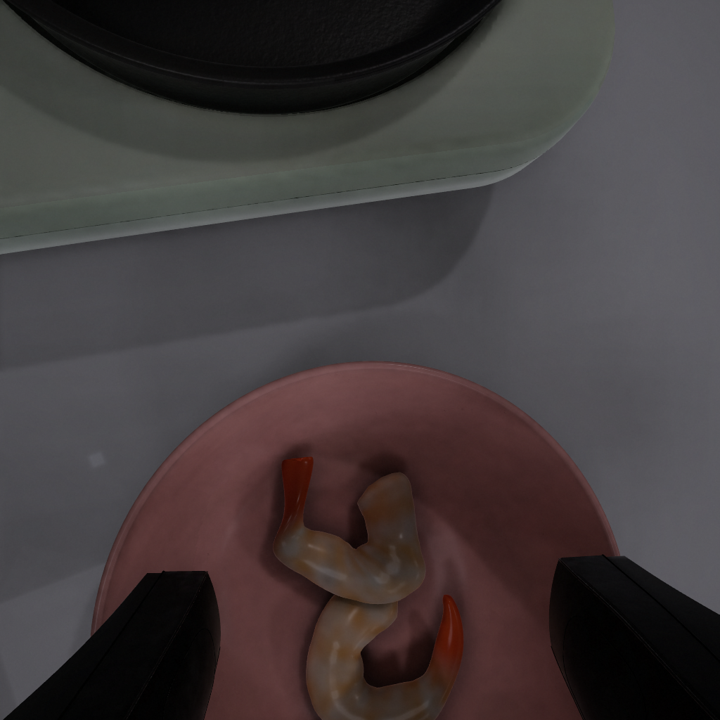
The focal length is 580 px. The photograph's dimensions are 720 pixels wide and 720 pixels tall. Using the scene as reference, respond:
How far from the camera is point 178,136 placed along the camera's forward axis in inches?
5.47

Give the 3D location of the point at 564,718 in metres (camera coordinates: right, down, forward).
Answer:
(0.055, 0.096, 0.155)

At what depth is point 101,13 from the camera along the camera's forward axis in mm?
151

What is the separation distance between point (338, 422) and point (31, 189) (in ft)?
0.328

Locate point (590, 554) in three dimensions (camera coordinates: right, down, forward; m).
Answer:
(0.062, 0.052, 0.155)

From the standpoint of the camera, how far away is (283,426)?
168 millimetres

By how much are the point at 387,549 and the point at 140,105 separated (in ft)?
0.439

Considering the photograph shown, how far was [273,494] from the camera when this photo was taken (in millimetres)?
180

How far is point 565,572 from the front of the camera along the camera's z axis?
0.106 meters

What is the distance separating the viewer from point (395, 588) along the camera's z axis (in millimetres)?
166

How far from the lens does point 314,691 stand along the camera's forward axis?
0.557 feet

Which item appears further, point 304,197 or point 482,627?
point 482,627

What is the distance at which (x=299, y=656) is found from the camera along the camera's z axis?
0.589 ft

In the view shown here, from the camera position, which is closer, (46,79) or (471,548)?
(46,79)

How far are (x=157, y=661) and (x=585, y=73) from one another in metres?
0.171

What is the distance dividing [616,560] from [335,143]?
113mm

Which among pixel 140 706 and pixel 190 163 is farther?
pixel 190 163
